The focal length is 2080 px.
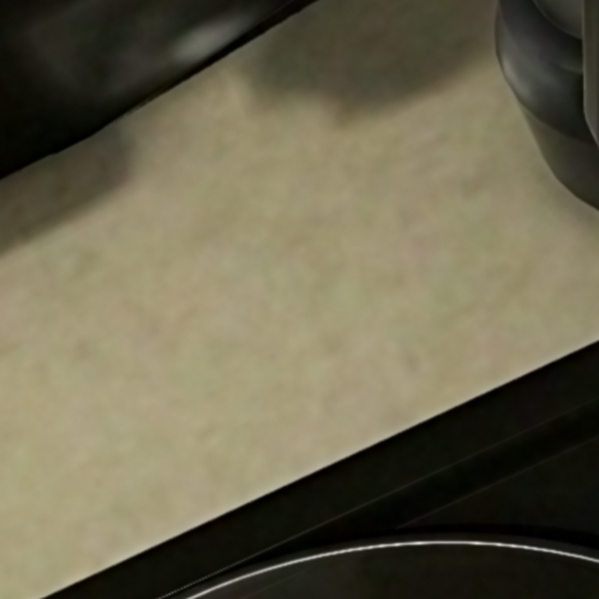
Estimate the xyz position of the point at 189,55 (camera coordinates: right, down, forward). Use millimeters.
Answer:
(-36, -81, 691)

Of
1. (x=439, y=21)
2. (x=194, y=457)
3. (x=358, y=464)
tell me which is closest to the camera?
(x=358, y=464)

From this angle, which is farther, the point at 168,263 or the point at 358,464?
the point at 168,263

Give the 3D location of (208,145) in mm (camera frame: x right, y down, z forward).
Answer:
(-30, -51, 689)

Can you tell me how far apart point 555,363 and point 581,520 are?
0.042 meters

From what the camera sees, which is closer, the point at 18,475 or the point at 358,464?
the point at 358,464

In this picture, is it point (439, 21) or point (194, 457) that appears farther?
point (439, 21)

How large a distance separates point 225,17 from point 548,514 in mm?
221

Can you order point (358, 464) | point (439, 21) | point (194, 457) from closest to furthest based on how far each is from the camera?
1. point (358, 464)
2. point (194, 457)
3. point (439, 21)

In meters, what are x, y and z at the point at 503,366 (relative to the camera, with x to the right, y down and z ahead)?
(0.060, 0.020, 0.617)

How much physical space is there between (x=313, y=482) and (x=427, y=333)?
0.087m

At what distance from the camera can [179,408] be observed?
25.52 inches

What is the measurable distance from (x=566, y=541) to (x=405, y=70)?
19.6 cm

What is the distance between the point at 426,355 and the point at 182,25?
5.52 inches

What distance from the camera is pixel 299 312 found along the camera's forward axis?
25.55 inches

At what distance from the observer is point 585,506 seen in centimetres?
54.3

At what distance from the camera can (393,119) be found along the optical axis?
0.669 meters

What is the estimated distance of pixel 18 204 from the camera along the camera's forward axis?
27.77 inches

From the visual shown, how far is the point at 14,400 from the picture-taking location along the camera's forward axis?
671 millimetres

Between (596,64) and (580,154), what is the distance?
0.258 meters

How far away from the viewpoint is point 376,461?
1.828ft

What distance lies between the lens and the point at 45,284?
68.7 cm

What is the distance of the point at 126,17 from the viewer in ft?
2.193
